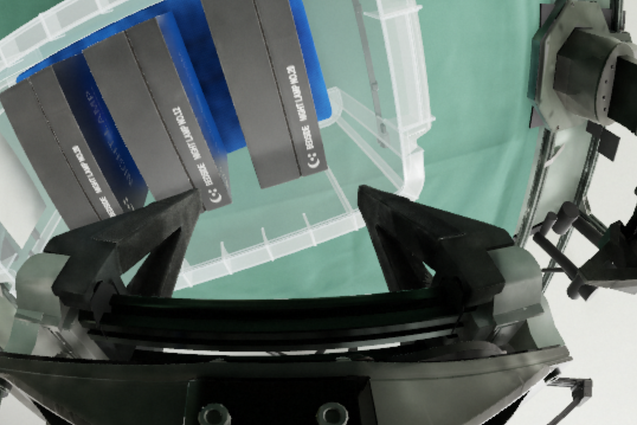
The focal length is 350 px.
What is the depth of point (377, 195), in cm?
14.2
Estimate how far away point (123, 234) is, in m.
0.098
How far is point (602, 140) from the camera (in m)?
0.422
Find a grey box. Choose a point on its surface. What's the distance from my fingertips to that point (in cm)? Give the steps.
Where the fingertips would meet: at (278, 190), depth ≈ 16.1 cm
Grey box: at (262, 141), depth ≈ 24.0 cm
Ahead = object depth − fingertip depth = 24.0 − 16.1 = 7.9 cm
Right of the fingertips ≈ -1.0 cm
Down from the fingertips ≈ -3.0 cm
Straight-line distance = √(ahead² + right² + down²) = √(7.9² + (-1.0)² + (-3.0)²) = 8.5 cm
